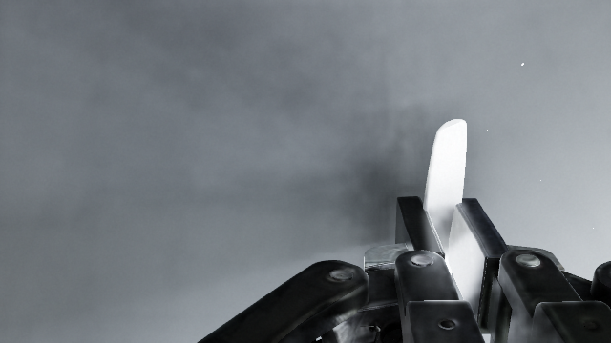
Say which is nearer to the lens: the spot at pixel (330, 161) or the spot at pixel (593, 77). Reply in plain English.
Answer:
The spot at pixel (330, 161) is closer to the camera.
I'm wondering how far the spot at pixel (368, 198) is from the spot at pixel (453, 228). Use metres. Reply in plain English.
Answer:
Around 0.026 meters, point to point.
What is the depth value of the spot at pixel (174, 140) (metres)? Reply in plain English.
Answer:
Depth: 0.132 meters.
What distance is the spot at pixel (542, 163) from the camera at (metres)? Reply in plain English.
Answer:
Close to 0.199 meters.
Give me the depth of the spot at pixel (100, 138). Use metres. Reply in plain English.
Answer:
The depth is 0.124 meters.
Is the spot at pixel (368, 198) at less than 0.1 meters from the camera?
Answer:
no
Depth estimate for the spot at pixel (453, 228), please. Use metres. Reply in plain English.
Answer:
It's 0.168 meters away.
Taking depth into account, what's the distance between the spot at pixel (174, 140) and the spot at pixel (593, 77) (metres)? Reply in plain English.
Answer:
approx 0.132 meters
